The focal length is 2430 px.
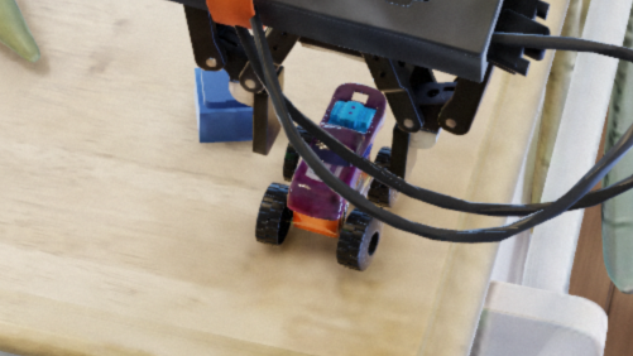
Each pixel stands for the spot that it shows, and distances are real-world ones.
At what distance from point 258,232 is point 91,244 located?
0.076m

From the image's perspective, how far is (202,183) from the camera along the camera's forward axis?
3.652 ft

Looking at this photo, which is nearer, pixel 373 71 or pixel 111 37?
pixel 373 71

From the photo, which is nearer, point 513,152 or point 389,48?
point 389,48

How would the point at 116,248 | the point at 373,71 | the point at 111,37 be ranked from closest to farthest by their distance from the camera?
the point at 373,71, the point at 116,248, the point at 111,37

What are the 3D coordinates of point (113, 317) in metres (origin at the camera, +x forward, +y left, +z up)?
(1.054, 0.088, -0.060)

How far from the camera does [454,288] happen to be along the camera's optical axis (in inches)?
42.34

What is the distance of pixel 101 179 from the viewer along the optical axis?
3.649ft

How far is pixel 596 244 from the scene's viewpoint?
2367 mm

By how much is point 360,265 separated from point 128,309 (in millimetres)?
103

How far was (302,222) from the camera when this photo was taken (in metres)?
1.071

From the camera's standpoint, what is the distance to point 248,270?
1.075 meters

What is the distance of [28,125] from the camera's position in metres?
1.136

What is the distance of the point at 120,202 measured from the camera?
1102 mm

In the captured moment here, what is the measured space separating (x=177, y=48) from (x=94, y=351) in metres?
0.192

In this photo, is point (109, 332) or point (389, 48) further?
point (109, 332)

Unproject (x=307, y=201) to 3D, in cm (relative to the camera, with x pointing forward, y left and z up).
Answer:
(105.5, 0.4, -1.0)

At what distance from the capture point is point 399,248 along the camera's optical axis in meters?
1.089

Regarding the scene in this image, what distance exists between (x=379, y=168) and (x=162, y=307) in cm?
18.3

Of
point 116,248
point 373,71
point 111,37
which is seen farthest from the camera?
point 111,37

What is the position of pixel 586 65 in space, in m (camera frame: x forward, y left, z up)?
(1.316, -0.146, 0.061)

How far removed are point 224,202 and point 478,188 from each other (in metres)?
0.118
